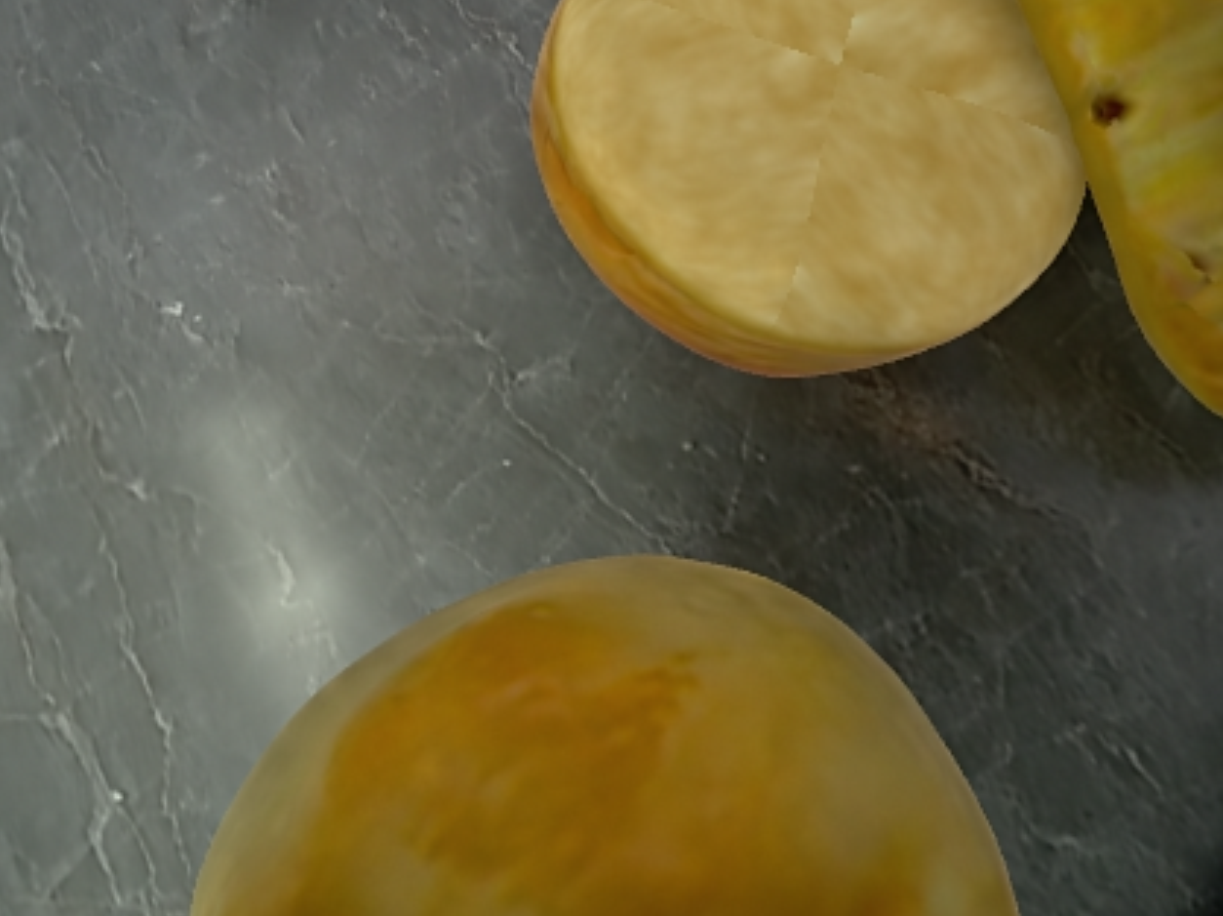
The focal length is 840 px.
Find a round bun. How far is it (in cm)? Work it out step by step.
Position in the image: (879, 112)
Edges: (559, 218), (1023, 19)
Span in pixels = √((1023 - 559)² + (218 - 19)²) = 505 px
Real span ≈ 8.7 cm
Distance from the camera = focal length × real span / span in pixels = 840 × 8.7 / 505 = 14.5 cm
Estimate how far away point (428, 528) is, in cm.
18.6
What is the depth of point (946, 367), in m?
0.172
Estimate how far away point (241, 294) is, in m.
0.203
